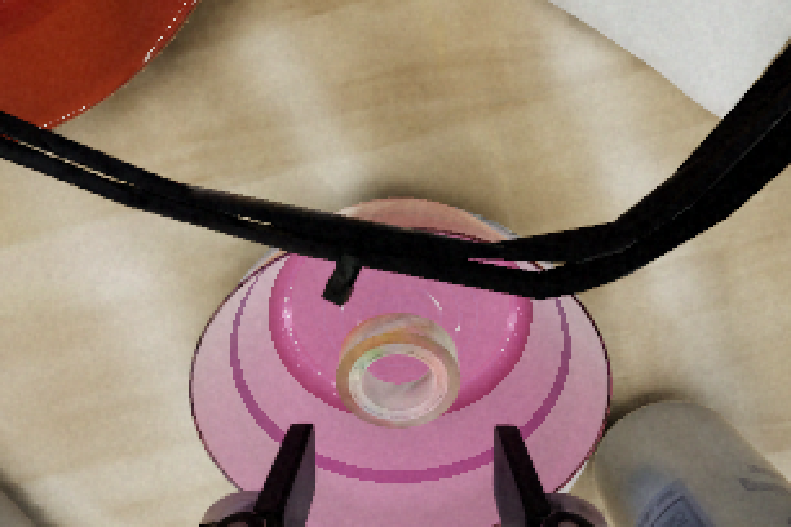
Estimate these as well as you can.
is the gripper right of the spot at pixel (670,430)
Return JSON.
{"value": false}
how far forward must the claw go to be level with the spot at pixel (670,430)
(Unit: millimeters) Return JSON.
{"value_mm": 39}
